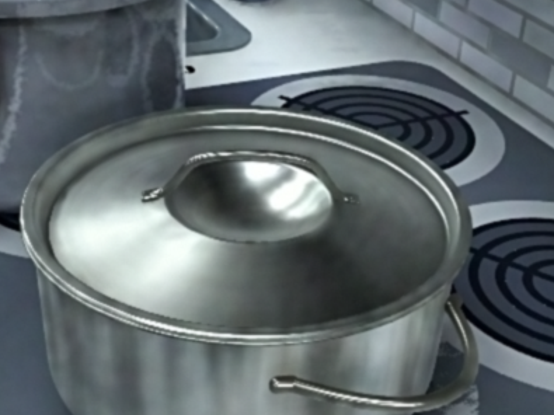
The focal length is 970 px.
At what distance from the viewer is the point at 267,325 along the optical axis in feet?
0.747

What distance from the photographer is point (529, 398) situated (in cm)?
28.6

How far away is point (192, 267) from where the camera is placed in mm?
241

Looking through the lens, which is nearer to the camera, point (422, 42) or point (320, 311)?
point (320, 311)

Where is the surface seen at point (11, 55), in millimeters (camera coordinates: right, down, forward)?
(-84, -49, 320)

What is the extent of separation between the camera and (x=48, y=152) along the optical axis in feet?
1.117

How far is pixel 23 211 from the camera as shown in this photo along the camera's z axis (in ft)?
0.837

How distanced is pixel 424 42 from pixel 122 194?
30.3 centimetres

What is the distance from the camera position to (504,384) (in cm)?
29.1

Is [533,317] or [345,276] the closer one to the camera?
[345,276]

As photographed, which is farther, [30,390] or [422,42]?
[422,42]

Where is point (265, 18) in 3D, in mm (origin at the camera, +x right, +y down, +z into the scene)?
(-6, -106, 551)

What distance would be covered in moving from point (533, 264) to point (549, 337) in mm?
43

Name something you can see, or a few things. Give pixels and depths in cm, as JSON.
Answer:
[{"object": "silver metal pot lid", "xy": [344, 248], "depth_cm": 25.0}]

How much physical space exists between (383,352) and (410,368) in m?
0.017

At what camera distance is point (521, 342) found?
1.014 feet

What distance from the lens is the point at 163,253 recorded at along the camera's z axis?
0.245m

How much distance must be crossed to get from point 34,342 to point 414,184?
12.4 cm
